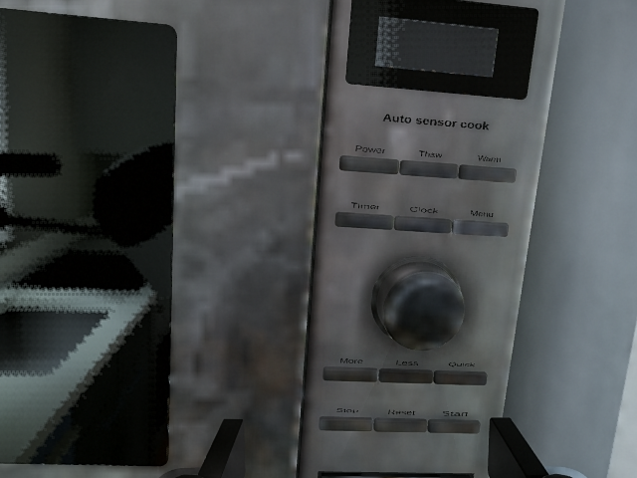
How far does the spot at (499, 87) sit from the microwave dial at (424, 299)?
around 8 cm
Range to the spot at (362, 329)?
around 21 cm
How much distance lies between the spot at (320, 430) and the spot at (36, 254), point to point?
around 13 cm
